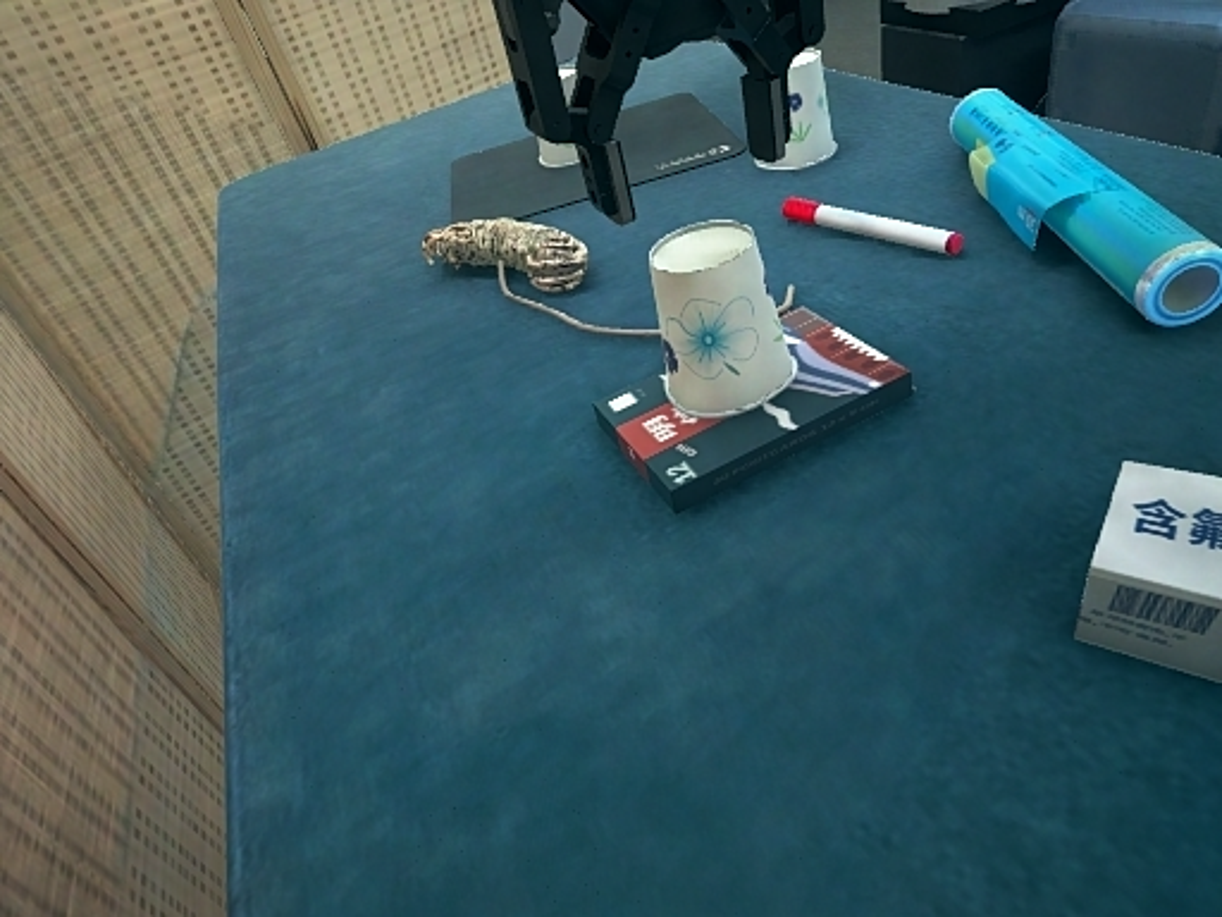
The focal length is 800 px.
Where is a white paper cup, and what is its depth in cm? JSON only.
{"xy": [750, 361], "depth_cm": 40.8}
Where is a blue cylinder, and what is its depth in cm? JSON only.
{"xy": [1001, 137], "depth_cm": 55.3}
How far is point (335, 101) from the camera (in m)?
1.300
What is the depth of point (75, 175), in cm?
114.6
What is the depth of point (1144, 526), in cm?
27.8
